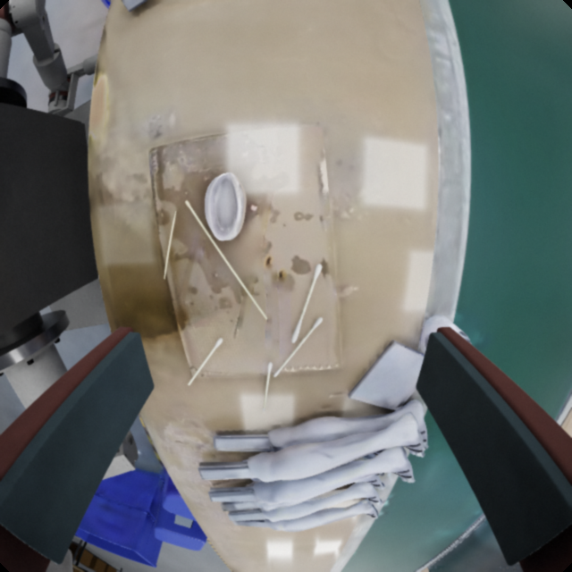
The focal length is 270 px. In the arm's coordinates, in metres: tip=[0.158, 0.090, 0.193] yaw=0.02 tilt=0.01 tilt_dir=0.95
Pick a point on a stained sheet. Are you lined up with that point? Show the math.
Stained sheet: at (299, 236)
Spot straight below the gripper: (284, 254)
Gap right in the picture: about 0.011 m
Gap up in the picture: about 0.014 m
Picture right, in the arm's axes = (cos(yaw), sin(yaw)) = (cos(0.02), sin(0.02)) = (1.000, 0.020)
Picture up, in the arm's axes = (-sin(yaw), cos(yaw)) = (-0.020, 1.000)
Move = gap right * picture right + gap up * picture up = 0.011 * (1.000, 0.020) + 0.014 * (-0.020, 1.000) = (0.011, 0.014) m
New position = tip + move = (0.158, 0.090) + (0.011, 0.014) = (0.169, 0.104) m
Distance to move = sqrt(0.011^2 + 0.014^2) = 0.018 m
Lined up (within 0.02 m)? 0.018 < 0.02, so yes
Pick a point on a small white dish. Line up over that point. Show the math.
Small white dish: at (218, 194)
Spot straight below the gripper: (284, 254)
Gap right in the picture: about -0.048 m
Gap up in the picture: about 0.046 m
Picture right, in the arm's axes = (cos(yaw), sin(yaw)) = (cos(0.02), sin(0.02)) = (1.000, 0.020)
Picture up, in the arm's axes = (-sin(yaw), cos(yaw)) = (-0.020, 1.000)
Move = gap right * picture right + gap up * picture up = -0.048 * (1.000, 0.020) + 0.046 * (-0.020, 1.000) = (-0.049, 0.045) m
New position = tip + move = (0.158, 0.090) + (-0.049, 0.045) = (0.109, 0.135) m
Distance to move = sqrt((-0.049)^2 + 0.045^2) = 0.067 m
Lined up before moving (within 0.02 m)? 0.067 >= 0.02, so no
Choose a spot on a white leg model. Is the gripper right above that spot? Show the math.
White leg model: at (275, 463)
Spot straight below the gripper: (284, 254)
Gap right in the picture: about -0.009 m
Gap up in the picture: about -0.178 m
Picture right, in the arm's axes = (cos(yaw), sin(yaw)) = (cos(0.02), sin(0.02)) = (1.000, 0.020)
Picture up, in the arm's axes = (-sin(yaw), cos(yaw)) = (-0.020, 1.000)
Move = gap right * picture right + gap up * picture up = -0.009 * (1.000, 0.020) + (-0.178) * (-0.020, 1.000) = (-0.005, -0.178) m
New position = tip + move = (0.158, 0.090) + (-0.005, -0.178) = (0.153, -0.088) m
Distance to move = sqrt((-0.005)^2 + (-0.178)^2) = 0.178 m
Lined up (within 0.02 m)? 0.178 >= 0.02, so no
